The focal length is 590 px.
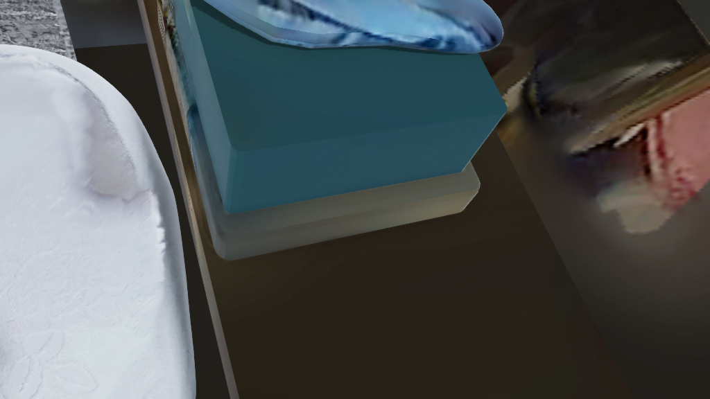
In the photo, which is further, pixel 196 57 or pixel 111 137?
pixel 111 137

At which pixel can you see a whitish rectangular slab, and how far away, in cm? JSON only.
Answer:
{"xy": [319, 222], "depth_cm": 67.3}

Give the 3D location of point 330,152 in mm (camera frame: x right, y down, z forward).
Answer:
(-25, -48, 595)

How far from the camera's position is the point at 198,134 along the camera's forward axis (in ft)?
2.251

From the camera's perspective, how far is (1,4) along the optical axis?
1.357m

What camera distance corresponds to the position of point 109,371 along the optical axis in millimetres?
833

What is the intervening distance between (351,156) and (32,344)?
55.3 centimetres

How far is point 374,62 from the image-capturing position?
2.087 ft

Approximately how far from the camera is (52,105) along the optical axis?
101.5 cm

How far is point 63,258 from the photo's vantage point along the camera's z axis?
2.926 ft

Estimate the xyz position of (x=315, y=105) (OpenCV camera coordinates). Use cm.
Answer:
(-3.9, -9.4, 58.8)

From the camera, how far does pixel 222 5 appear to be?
1.874 feet

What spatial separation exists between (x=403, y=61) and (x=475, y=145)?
0.132 meters

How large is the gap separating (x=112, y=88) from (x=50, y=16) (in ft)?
1.626

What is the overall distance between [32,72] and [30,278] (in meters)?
0.395

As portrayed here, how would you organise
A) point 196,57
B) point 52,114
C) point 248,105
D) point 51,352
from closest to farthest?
point 248,105
point 196,57
point 51,352
point 52,114

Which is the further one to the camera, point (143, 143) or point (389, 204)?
point (143, 143)

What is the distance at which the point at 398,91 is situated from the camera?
0.624 metres
